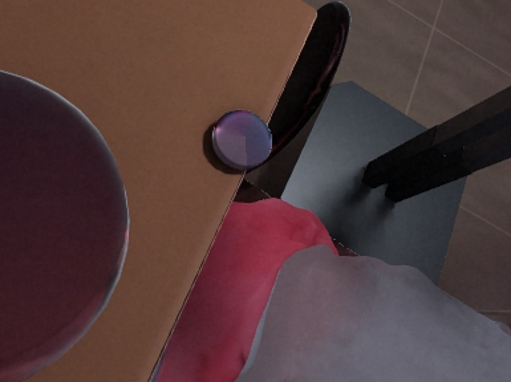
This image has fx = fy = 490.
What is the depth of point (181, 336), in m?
0.829
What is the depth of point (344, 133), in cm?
168.5
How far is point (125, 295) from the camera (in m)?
0.374
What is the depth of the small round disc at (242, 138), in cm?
45.7
